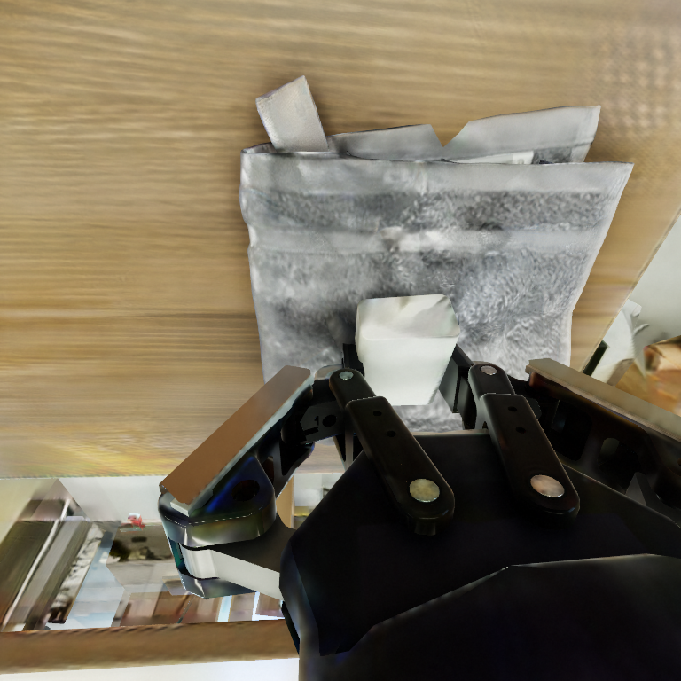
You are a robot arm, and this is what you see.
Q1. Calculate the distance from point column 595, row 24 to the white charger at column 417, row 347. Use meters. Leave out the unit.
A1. 0.138

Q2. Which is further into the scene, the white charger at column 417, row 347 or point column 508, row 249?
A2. point column 508, row 249

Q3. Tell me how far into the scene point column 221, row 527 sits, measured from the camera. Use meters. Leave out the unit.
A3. 0.071

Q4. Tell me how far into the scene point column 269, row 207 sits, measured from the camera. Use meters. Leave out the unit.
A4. 0.141

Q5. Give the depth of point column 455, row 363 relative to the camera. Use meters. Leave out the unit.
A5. 0.136

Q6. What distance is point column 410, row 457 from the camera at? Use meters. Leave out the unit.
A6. 0.080

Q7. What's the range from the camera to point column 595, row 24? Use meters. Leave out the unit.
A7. 0.130

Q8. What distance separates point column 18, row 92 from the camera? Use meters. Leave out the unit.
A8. 0.134

